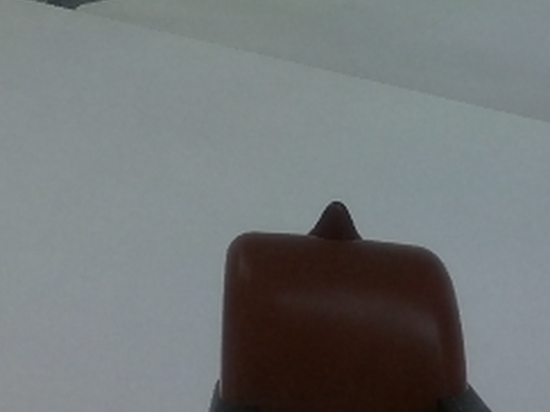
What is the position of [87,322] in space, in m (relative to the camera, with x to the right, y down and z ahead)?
(-0.071, 0.044, 0.372)

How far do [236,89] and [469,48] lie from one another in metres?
0.213

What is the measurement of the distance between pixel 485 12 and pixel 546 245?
0.471 meters

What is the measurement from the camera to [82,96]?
618mm

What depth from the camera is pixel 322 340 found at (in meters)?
0.129

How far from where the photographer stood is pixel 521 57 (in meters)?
0.728

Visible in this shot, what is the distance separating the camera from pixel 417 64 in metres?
0.704

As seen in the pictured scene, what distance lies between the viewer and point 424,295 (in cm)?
13.4

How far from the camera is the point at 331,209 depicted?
0.145 metres

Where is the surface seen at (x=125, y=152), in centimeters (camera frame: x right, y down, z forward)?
(-8.1, -2.9, 53.1)

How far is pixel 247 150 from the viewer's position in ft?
1.763

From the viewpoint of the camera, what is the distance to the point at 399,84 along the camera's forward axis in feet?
2.156

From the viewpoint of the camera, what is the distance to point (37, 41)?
733 millimetres

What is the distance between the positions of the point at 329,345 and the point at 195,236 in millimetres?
314

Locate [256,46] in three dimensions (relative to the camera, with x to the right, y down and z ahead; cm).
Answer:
(-1.4, -12.2, 73.9)
